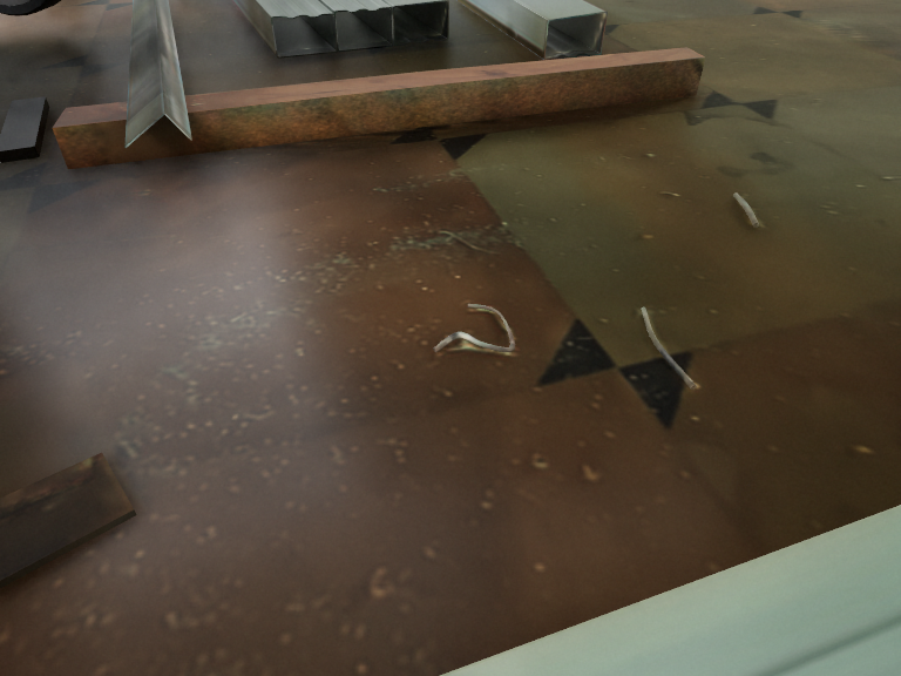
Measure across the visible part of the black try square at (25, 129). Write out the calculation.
Real size: about 3.3 cm
Endpoints: (3, 125), (44, 134)
Apparent size = sqrt((44 - 3)^2 + (134 - 125)^2) = 42 px
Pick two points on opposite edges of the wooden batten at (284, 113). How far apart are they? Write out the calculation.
Real size: about 56.3 cm
Endpoints: (56, 139), (702, 67)
Apparent size = sqrt((702 - 56)^2 + (139 - 67)^2) = 650 px
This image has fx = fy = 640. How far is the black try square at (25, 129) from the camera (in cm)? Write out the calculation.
Distance = focal length * real size / apparent size = 640 * 3.3 / 42 = 50.3 cm
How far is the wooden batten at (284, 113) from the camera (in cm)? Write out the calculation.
Distance = focal length * real size / apparent size = 640 * 56.3 / 650 = 55.4 cm
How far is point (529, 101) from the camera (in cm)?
58.2
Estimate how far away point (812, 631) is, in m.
0.174
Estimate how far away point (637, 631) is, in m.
0.172
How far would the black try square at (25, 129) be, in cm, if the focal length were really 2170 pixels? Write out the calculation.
Distance = focal length * real size / apparent size = 2170 * 3.3 / 42 = 170.5 cm
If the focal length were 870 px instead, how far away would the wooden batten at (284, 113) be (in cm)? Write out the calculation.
Distance = focal length * real size / apparent size = 870 * 56.3 / 650 = 75.4 cm
